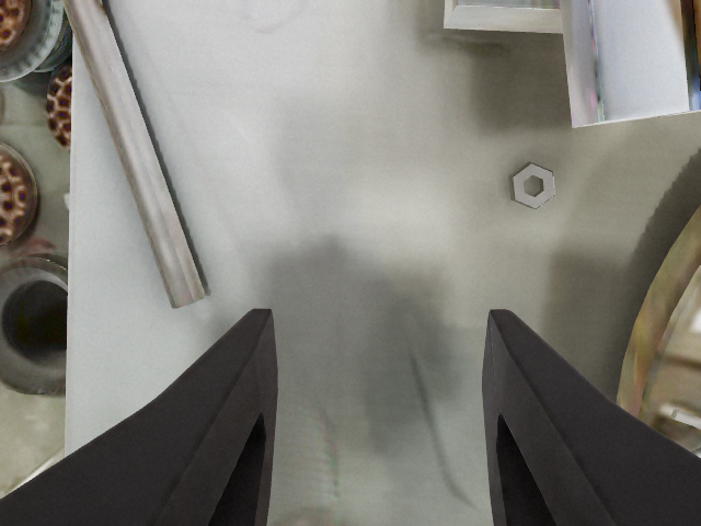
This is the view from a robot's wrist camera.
Prompt: Gripper needs to go left or right to reach the nut?
Response: right

Prompt: Gripper needs to go left or right to reach point (160, 235)?
Response: left

Prompt: Gripper needs to go left or right to reach point (624, 364)?
Response: right

Prompt: Gripper needs to go left or right to reach point (521, 167)?
Response: right

Prompt: What is the distance between the camera and the nut?
Response: 7.0 inches

Prompt: If the gripper moves 1.1 inches in the direction it points, is it still short of point (521, 167), or not? Answer yes or no.
Response: yes

